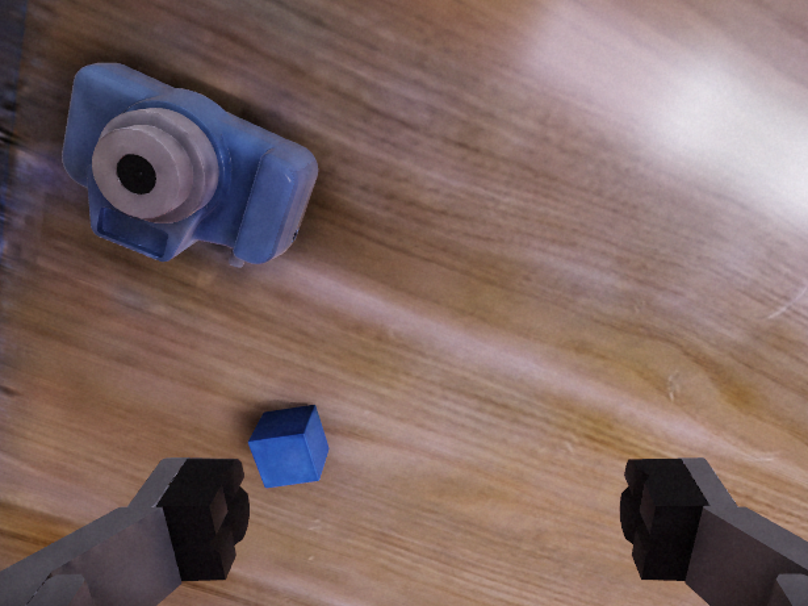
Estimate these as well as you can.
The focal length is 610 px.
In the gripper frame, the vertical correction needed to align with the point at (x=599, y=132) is 5.5 cm up.
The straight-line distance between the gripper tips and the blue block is 15.4 cm.
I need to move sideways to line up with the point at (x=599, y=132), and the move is 6.1 cm to the right.
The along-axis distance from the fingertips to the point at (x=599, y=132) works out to 14.3 cm.
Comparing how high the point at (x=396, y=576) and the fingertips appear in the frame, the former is lower.
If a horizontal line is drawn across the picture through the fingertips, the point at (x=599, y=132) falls above it.
